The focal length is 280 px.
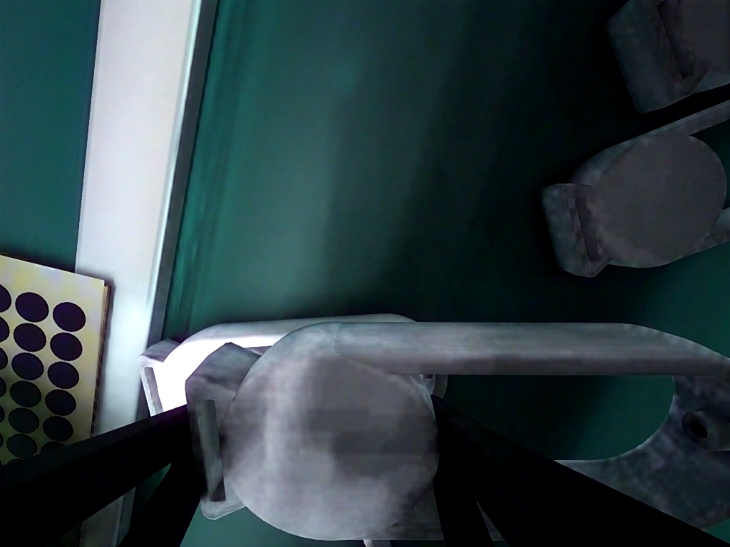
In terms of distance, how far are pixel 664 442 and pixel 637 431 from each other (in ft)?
0.342

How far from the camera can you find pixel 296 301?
146 mm

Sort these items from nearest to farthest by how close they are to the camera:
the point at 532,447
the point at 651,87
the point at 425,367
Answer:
the point at 425,367 → the point at 651,87 → the point at 532,447

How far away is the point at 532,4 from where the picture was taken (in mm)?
118

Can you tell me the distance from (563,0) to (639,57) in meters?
0.039

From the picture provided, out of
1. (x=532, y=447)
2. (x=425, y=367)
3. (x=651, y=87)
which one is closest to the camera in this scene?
(x=425, y=367)

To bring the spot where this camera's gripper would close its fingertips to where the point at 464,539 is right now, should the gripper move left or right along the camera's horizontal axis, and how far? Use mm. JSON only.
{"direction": "right", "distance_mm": 32}

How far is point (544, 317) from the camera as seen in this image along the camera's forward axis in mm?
146

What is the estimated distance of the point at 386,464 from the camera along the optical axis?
0.222 ft

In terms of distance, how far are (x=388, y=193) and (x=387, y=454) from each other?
0.105 m

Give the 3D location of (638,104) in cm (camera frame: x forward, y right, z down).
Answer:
(12.1, 11.6, -7.2)

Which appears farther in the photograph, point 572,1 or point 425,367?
point 572,1

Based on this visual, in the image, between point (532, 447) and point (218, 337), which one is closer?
point (218, 337)

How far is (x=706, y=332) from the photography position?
0.147 meters

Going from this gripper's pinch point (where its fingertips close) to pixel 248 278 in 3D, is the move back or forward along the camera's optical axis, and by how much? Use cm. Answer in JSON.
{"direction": "forward", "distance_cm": 5.9}

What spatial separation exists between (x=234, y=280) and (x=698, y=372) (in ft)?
0.533

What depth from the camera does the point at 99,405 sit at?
0.147m

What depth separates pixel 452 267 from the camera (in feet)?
0.464

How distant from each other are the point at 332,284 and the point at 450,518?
0.101 m

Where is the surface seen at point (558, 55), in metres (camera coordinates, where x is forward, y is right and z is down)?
(0.122, 0.083, -0.094)

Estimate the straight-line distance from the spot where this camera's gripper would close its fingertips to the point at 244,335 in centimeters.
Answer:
6.3

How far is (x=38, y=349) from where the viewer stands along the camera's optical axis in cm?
13.4

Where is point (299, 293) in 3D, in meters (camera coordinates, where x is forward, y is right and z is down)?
(0.145, -0.034, 0.010)

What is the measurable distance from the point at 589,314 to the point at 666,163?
2.88 inches

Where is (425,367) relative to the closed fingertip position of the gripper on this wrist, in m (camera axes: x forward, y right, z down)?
(-0.021, 0.025, -0.021)

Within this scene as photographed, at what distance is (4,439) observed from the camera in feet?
0.475
